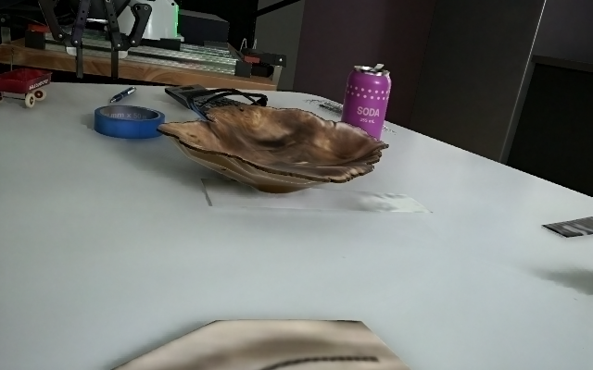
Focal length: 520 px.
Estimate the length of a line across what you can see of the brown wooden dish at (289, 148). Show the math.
Actual size ≈ 22.9 cm
Opposite edges: (171, 141), (379, 159)
Size in the image = √((379 − 171)² + (159 − 141)²) = 209 px
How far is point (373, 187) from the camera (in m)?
0.637
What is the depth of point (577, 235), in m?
0.571
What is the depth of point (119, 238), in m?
0.418
